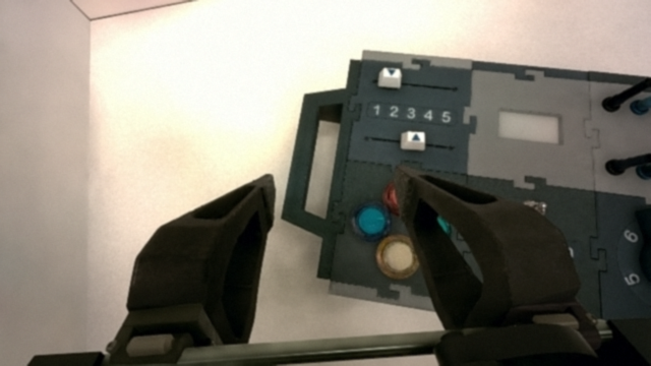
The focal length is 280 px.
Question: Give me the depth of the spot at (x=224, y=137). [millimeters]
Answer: 345 millimeters

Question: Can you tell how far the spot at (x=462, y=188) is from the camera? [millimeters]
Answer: 108 millimeters

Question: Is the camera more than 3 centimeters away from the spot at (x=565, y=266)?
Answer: yes

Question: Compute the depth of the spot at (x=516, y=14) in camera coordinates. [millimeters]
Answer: 365 millimeters

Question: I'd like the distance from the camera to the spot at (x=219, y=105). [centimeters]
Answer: 35.5 centimeters

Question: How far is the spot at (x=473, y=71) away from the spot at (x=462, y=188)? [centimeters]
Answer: 19.6 centimeters

